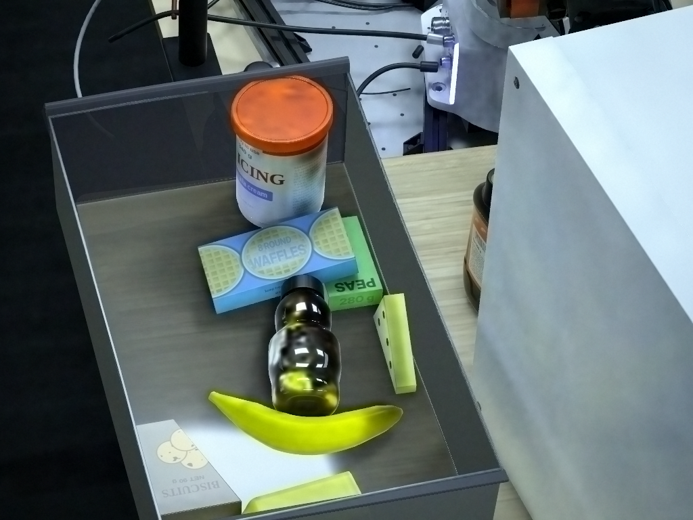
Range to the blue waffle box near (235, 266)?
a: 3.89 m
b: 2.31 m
b
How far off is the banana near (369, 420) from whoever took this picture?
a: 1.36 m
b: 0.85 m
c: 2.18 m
c
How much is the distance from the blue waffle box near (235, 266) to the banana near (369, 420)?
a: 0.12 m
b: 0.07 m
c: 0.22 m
c
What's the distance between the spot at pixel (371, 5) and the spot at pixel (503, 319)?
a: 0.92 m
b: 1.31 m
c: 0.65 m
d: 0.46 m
a
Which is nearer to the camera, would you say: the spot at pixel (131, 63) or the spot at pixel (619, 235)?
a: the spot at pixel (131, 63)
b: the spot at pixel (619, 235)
b
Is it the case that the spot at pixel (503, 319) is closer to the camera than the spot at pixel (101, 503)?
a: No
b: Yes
b
